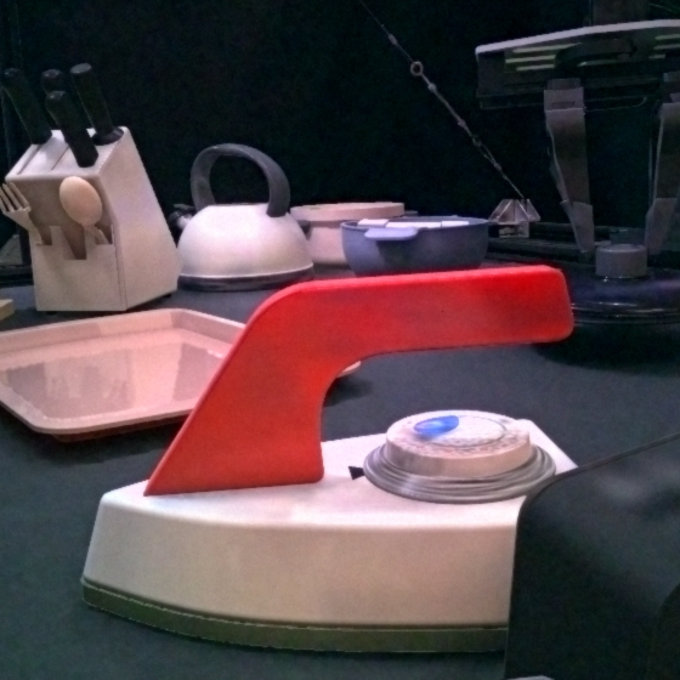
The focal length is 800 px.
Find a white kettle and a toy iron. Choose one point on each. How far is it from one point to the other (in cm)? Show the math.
White kettle: pixel (221, 244), depth ≈ 67.0 cm
Toy iron: pixel (366, 567), depth ≈ 17.0 cm
Difference across the image ≈ 16.3 cm
Depth difference = 67.0 - 17.0 = 50.0 cm
Distance = √(difference across the image² + depth difference²) = √(16.3² + 50.0²) = 52.6 cm
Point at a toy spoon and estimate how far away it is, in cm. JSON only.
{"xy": [78, 191], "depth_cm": 53.5}
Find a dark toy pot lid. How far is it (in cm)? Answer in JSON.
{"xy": [642, 296], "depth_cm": 38.0}
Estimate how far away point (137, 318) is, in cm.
51.2
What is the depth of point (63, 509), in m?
0.251
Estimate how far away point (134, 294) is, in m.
0.590
